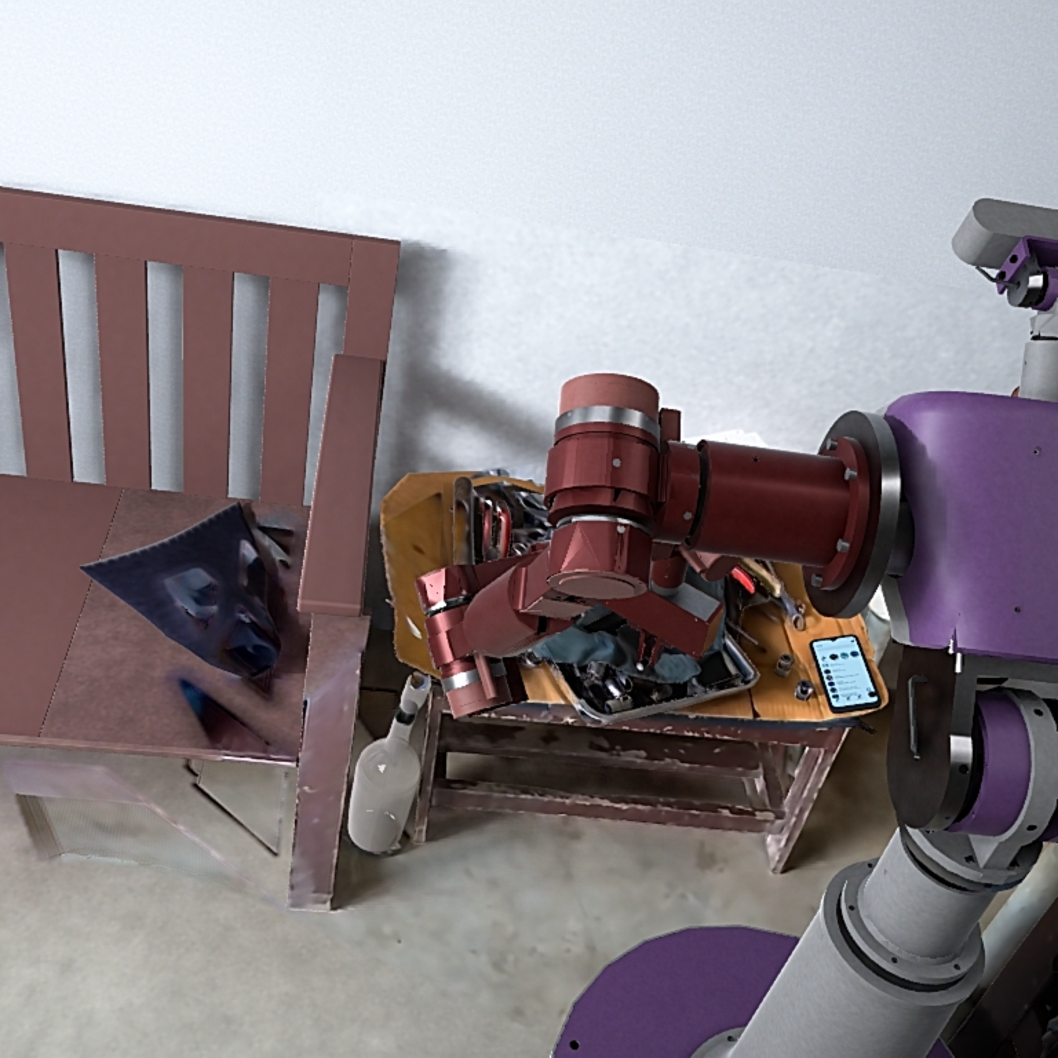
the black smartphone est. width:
0.08 m
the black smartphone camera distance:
1.95 m
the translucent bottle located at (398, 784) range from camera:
1.93 m
